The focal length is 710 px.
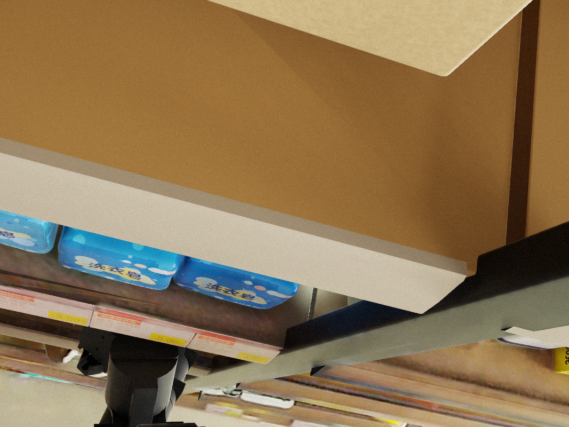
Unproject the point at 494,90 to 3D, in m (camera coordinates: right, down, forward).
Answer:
(0.100, -0.059, 0.340)

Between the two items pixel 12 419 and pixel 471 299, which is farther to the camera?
pixel 12 419

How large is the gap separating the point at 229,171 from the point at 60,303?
28.6 centimetres

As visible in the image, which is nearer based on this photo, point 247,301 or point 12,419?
point 247,301

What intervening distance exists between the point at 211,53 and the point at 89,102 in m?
0.057

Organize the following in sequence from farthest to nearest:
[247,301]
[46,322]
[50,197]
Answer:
[46,322], [247,301], [50,197]

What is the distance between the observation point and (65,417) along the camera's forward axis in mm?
1741

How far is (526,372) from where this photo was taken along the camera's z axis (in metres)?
0.623

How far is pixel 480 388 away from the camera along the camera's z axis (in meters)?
0.605

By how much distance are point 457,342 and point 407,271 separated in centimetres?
11.2

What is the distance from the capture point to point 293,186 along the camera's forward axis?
0.295 m

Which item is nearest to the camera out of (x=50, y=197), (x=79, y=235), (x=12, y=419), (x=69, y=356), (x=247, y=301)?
(x=50, y=197)

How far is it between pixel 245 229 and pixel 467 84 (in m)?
0.132

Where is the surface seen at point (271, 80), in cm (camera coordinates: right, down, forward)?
(-0.6, -5.8, 30.6)

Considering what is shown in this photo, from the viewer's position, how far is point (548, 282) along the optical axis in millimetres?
264

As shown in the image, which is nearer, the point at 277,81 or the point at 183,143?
the point at 183,143

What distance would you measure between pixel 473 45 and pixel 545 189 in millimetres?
75

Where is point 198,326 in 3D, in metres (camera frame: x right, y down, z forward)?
(-0.067, 0.088, 0.544)

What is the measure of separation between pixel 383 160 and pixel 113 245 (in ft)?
0.725

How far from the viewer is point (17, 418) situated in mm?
1709

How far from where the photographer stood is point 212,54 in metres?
0.301

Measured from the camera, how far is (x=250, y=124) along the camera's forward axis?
29.7 cm

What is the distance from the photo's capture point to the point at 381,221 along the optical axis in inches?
11.93
